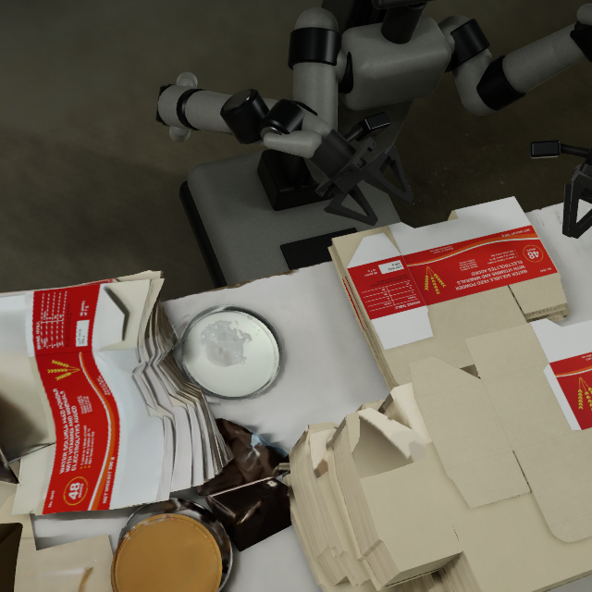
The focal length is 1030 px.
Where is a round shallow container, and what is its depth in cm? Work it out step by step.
Location: (228, 352)
Endpoints: (180, 352), (282, 352)
Apparent size = 282 - 180 = 102 px
Real size ≈ 14.8 cm
Depth = focal length * real size / apparent size = 1030 * 14.8 / 102 = 149.5 cm
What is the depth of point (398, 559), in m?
1.126
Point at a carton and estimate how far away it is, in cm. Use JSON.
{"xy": [178, 472], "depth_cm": 132.3}
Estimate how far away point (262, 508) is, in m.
1.347
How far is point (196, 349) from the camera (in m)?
1.474
